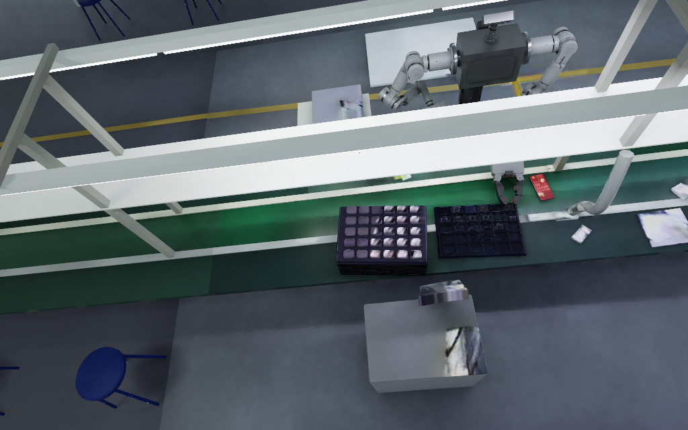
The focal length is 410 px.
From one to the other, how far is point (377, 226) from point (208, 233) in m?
1.112

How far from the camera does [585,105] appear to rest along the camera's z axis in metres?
1.261

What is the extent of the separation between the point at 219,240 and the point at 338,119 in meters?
1.141

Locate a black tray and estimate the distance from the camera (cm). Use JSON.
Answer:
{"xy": [446, 237], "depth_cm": 235.3}

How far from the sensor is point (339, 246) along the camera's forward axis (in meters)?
2.224

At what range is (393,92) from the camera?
248.4 centimetres

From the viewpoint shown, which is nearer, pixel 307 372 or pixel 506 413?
pixel 506 413

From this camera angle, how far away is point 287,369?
9.379 feet

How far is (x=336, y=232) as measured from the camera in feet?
8.168

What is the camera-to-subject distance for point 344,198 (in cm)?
259.6

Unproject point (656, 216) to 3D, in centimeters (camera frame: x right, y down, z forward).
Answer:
(170.8, 0.6, 224.1)

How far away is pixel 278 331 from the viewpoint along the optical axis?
2996 mm

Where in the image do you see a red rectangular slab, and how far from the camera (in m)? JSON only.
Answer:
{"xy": [544, 193], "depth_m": 2.402}

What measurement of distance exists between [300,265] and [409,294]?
97.0cm

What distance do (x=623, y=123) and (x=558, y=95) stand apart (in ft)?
0.981

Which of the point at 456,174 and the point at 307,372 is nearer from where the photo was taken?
the point at 456,174

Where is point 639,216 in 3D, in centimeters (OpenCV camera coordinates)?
(162.6, 0.6, 225.4)

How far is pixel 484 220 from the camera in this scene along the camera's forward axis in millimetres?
2365
